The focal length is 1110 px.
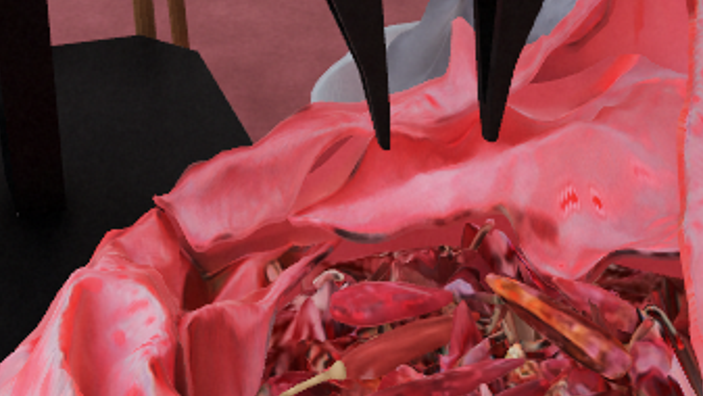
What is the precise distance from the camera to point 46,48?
1047 mm

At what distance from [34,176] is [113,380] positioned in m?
0.686

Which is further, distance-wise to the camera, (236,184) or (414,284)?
(236,184)

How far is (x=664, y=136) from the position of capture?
0.617m

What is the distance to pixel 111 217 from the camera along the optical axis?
1162 millimetres

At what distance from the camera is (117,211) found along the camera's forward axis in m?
1.171

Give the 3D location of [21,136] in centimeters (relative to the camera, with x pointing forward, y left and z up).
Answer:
(109.2, 32.5, 6.1)

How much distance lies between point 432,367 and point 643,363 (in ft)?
0.349

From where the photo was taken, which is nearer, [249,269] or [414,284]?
[414,284]

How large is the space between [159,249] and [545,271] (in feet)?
0.720

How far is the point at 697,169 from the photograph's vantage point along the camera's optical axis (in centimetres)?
44.8

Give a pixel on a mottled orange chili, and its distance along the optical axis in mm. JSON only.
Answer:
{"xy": [570, 328], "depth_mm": 551}

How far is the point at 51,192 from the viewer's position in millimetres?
1145

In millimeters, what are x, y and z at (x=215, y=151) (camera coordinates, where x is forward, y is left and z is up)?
(1274, 155, 54)

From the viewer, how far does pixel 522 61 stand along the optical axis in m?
0.650

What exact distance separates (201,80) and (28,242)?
1.190ft

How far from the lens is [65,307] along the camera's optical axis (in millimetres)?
495
